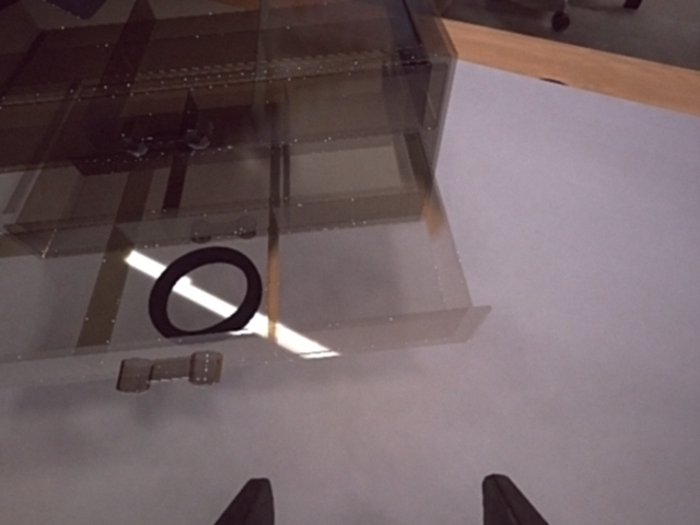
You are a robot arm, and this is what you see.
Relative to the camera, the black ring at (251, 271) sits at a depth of 16.1 centimeters.
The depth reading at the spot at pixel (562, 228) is 22.3 centimeters.
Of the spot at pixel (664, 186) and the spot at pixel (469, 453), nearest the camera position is the spot at pixel (469, 453).
